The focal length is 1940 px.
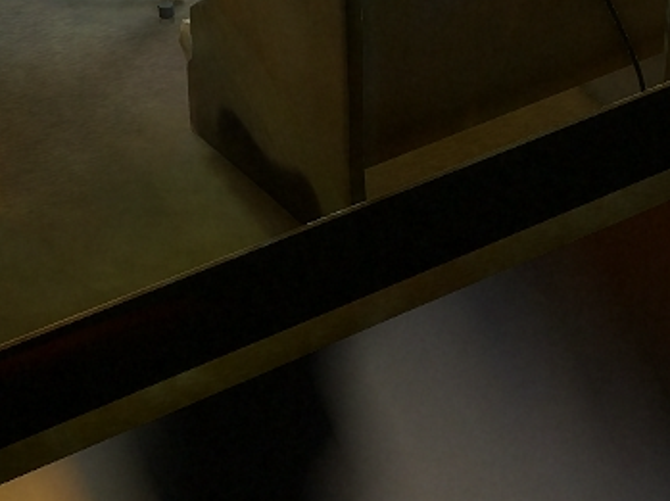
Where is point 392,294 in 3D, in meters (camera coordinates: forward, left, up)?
(1.997, -0.059, -0.045)

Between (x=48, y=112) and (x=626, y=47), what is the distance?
27.36 inches

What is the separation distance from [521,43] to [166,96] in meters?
0.512

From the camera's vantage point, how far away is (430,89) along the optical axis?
1.963m

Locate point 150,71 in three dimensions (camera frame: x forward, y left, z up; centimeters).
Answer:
(237.5, 22.6, 21.9)

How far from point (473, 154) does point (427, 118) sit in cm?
23.1

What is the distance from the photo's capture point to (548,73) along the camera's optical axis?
2.045 meters

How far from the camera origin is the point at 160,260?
6.755ft

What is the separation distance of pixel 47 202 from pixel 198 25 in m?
0.259

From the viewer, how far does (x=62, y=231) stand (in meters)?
2.108

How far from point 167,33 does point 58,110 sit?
21.2 cm

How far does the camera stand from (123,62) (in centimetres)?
239.6

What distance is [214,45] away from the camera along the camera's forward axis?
2131 millimetres

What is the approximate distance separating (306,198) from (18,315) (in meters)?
0.328

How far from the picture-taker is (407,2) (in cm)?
188.7

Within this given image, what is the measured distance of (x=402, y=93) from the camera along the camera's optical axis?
1.944 m

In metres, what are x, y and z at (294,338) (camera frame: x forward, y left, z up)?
(1.944, 0.040, -0.088)

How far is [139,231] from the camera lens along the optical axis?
6.900 ft
